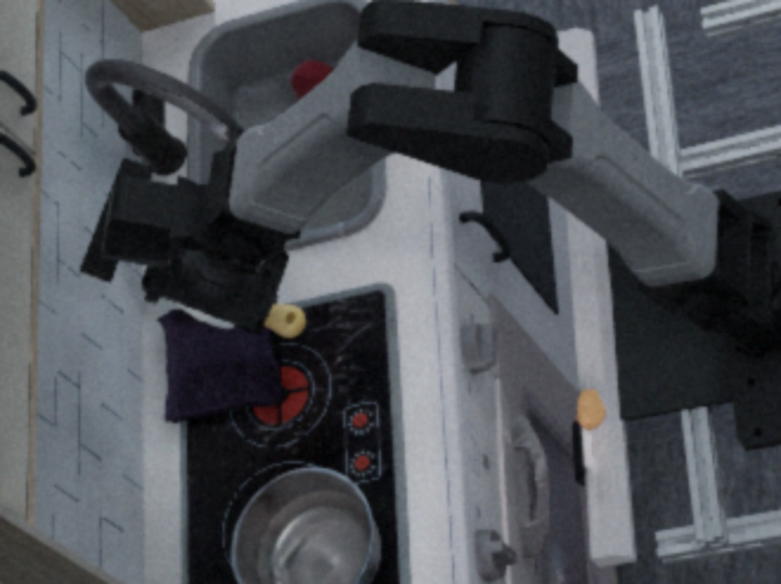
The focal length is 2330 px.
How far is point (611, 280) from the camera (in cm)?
180.1
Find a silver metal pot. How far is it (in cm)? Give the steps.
Location: (311, 511)
Opposite edges: (232, 542), (380, 542)
Apparent size = 380 - 232 = 148 px
Actual size ~ 12.0 cm
Depth = focal length * actual size / apparent size = 2330 * 12.0 / 148 = 188.9 cm
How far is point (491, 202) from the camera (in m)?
2.068
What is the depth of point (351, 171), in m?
1.529
